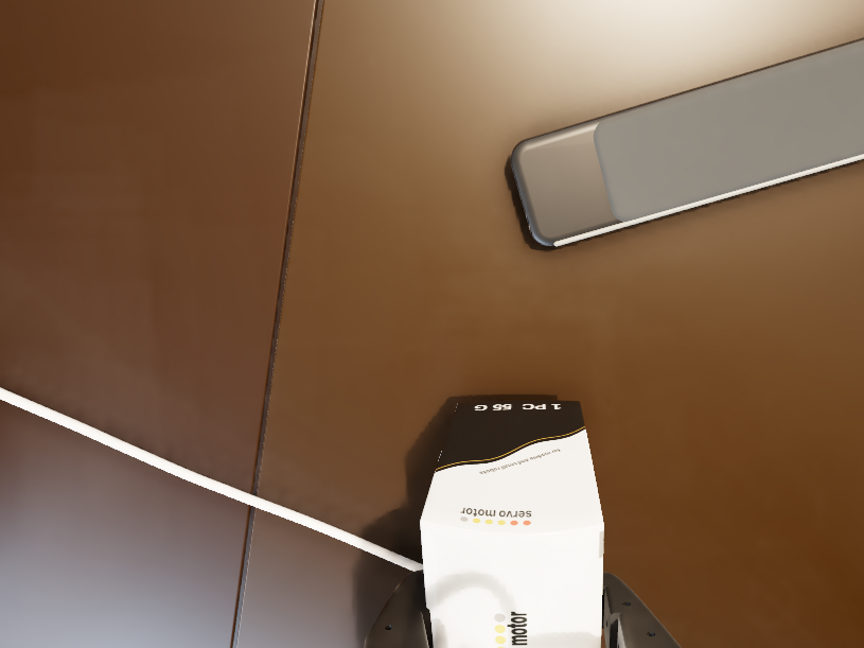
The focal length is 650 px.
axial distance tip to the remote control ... 0.05 metres
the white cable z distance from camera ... 0.21 metres
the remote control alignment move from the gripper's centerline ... 0.09 metres right and 0.11 metres up
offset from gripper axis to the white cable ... 0.17 metres left and 0.02 metres up
